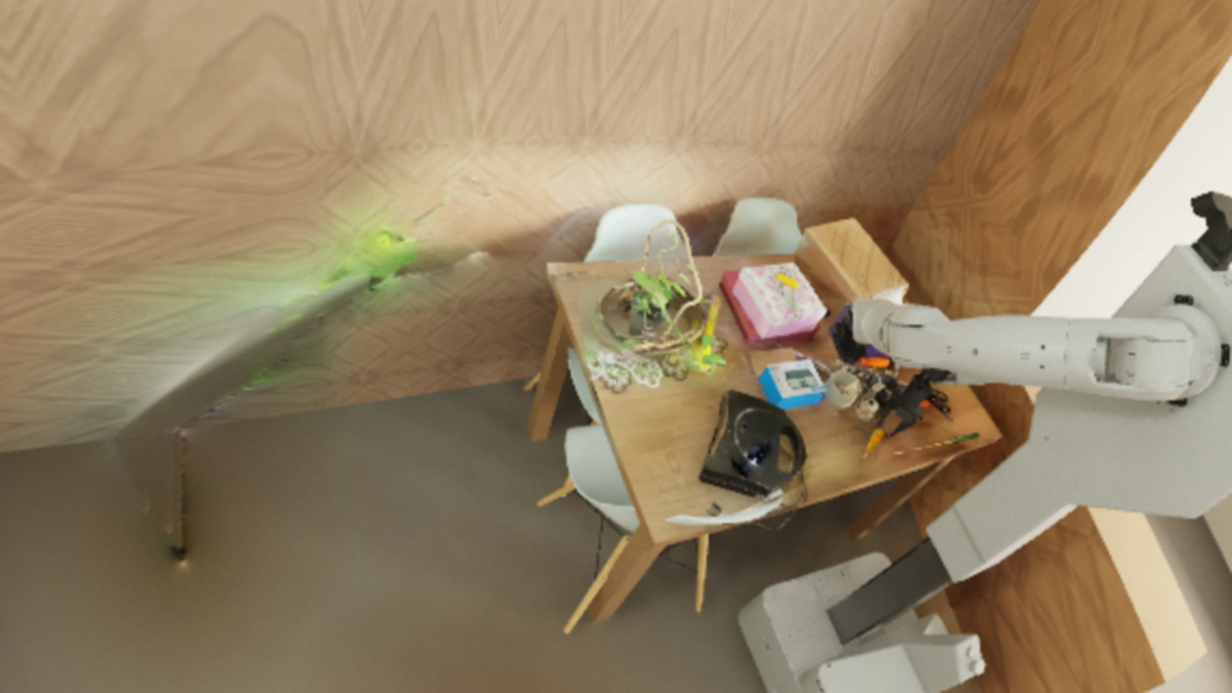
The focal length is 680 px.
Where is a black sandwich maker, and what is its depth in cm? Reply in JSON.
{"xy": [742, 446], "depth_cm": 144.7}
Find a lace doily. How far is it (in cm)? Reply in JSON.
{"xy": [642, 373], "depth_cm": 160.3}
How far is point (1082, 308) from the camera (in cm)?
217.9
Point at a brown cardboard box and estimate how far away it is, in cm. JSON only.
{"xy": [843, 255], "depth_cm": 199.4}
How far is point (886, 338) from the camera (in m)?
1.267
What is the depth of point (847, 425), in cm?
170.4
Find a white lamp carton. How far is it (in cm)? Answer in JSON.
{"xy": [785, 377], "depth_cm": 166.0}
